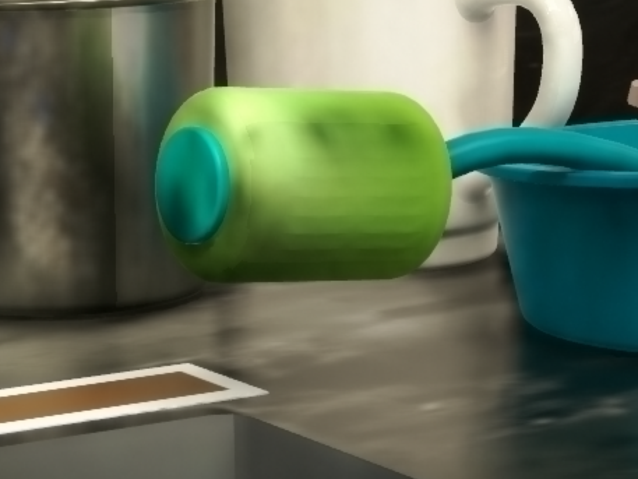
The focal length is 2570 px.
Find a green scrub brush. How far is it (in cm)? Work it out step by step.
Position in the image: (366, 169)
Opposite edges: (396, 92), (396, 277)
Apparent size = 277 - 92 = 185 px
Physical size: about 3.8 cm
Depth = focal length * physical size / apparent size = 2570 * 3.8 / 185 = 52.8 cm
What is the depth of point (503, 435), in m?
0.495
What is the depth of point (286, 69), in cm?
66.0
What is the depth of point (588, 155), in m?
0.549
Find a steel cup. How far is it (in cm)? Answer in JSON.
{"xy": [20, 92], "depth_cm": 61.0}
